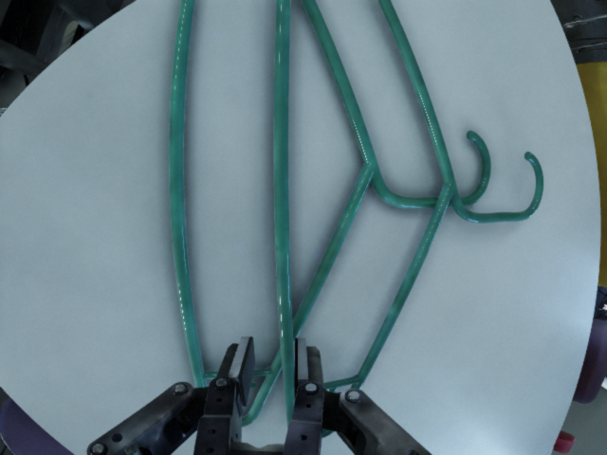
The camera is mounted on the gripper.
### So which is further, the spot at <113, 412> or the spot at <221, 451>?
spot at <113, 412>

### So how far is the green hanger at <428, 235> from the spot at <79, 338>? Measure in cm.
26.4

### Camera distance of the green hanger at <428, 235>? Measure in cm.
18.9

